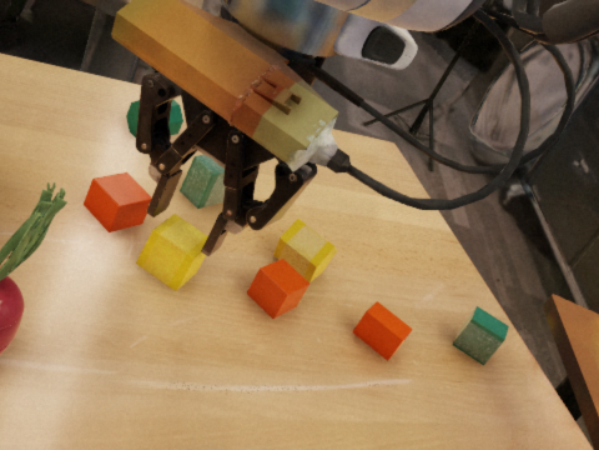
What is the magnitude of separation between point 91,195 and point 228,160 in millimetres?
145

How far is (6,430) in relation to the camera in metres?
0.45

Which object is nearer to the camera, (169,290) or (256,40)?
(256,40)

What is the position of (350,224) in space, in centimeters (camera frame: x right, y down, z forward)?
(5.0, -0.1, 79.7)

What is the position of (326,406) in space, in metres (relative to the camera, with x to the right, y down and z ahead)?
(0.019, 0.132, 0.585)

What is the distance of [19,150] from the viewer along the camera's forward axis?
0.66 meters

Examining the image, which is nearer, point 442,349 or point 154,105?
point 154,105

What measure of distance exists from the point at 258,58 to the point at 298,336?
25.5 cm

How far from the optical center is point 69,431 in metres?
0.47

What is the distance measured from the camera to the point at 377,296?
0.72 meters

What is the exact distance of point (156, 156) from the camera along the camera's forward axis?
58.2 cm

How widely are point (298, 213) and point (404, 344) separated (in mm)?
168

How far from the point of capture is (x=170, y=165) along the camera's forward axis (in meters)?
0.57

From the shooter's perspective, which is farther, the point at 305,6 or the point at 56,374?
the point at 56,374

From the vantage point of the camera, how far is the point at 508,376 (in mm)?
714

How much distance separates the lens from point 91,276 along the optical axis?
58.1cm

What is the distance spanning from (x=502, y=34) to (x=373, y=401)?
30.1cm
